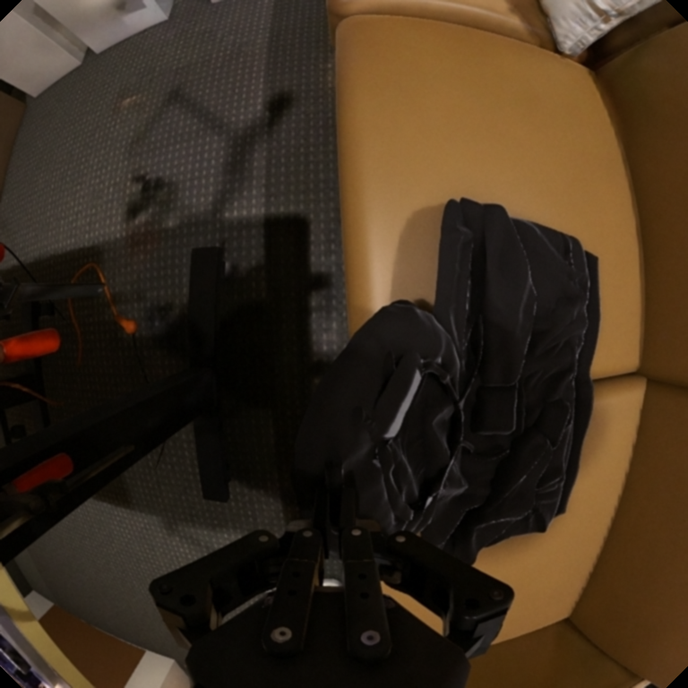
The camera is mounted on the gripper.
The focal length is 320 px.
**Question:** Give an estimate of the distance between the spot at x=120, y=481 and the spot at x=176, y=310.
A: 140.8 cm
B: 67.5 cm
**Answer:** B

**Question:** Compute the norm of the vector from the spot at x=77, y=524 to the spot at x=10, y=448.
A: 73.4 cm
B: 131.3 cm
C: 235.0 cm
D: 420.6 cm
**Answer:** B

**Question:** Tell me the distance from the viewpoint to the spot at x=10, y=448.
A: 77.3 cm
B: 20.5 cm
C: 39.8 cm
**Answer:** B

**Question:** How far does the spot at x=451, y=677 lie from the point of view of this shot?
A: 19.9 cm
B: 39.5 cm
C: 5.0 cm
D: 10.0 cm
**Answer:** C

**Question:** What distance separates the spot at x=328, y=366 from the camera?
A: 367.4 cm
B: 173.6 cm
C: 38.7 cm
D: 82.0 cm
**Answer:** D

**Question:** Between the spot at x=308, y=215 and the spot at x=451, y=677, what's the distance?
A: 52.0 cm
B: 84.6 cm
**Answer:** B

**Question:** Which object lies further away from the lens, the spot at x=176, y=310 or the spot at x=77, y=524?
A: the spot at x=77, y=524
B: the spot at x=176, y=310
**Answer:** A

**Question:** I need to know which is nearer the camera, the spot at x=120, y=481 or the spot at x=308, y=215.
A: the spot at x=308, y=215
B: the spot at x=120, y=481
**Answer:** A

